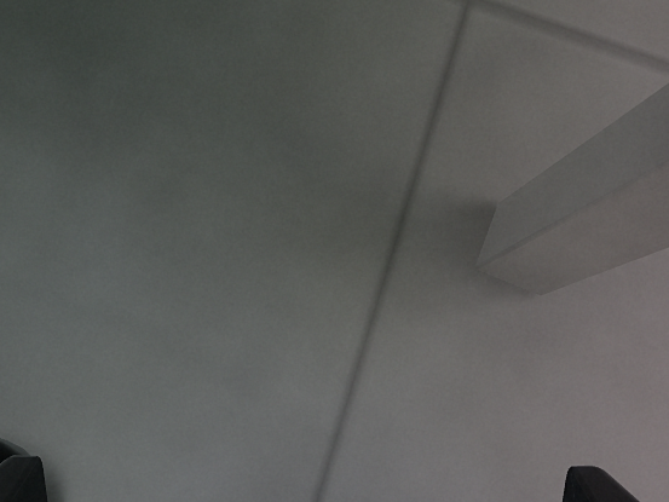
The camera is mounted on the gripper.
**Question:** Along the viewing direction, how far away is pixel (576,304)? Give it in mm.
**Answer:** about 653 mm

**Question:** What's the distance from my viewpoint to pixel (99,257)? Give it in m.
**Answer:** about 0.623 m

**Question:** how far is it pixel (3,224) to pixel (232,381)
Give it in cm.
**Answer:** about 14.4 cm

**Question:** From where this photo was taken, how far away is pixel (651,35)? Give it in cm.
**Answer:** about 68.2 cm

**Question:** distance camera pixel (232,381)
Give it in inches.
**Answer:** about 24.5 in

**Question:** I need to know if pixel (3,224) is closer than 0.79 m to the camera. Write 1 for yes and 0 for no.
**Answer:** 1

